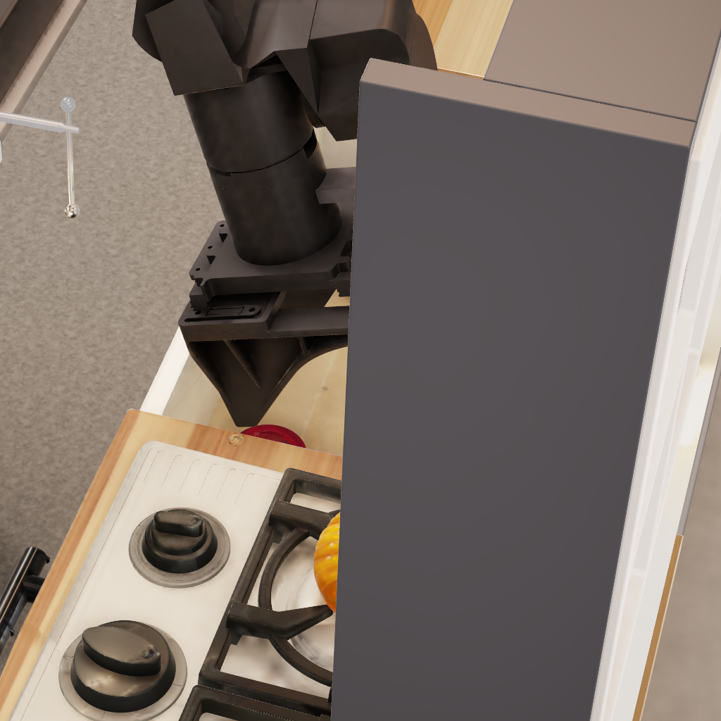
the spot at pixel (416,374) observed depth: 669 mm.
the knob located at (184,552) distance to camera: 1139 mm.
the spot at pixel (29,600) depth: 1201 mm.
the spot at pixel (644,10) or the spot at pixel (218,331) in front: The spot at pixel (644,10).
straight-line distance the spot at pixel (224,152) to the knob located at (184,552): 197 mm.
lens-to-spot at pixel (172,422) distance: 1231 mm.
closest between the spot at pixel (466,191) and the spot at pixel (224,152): The spot at pixel (466,191).
